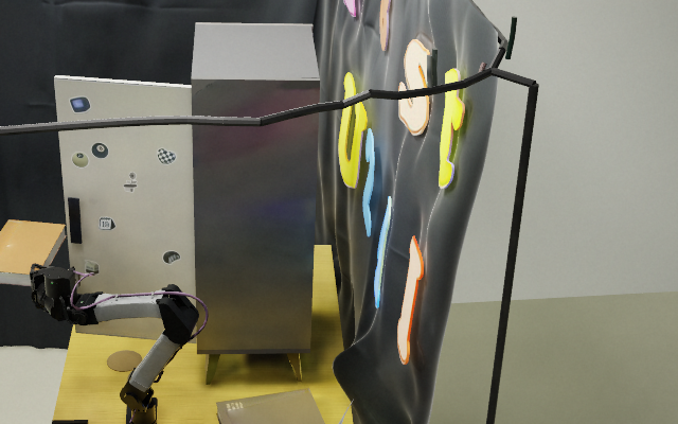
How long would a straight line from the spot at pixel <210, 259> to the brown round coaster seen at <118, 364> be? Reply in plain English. Looks like 1.7 ft.
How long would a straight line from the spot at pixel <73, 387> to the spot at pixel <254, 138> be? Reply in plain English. Looks like 3.1 ft.
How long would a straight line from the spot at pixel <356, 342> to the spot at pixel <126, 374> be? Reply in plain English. Looks like 2.2 ft.
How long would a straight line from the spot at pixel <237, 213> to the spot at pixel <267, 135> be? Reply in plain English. Looks like 0.8 ft.
